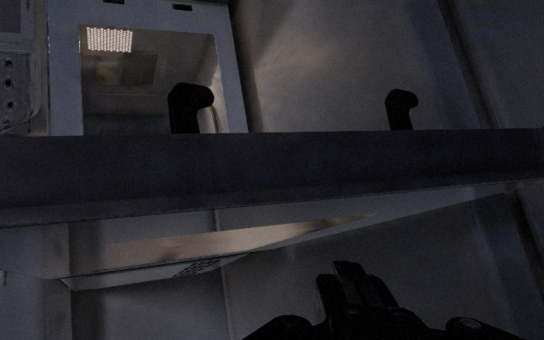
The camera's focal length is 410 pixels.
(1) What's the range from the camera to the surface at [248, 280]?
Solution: Approx. 636 mm
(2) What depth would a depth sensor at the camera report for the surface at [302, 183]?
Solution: Approx. 135 mm
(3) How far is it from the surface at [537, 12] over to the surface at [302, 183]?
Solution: Approx. 335 mm
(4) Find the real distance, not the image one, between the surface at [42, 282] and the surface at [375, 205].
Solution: Approx. 537 mm
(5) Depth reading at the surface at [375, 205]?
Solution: Approx. 177 mm
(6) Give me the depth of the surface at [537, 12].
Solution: Approx. 352 mm
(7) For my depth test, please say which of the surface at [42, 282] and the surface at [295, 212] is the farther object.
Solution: The surface at [42, 282]
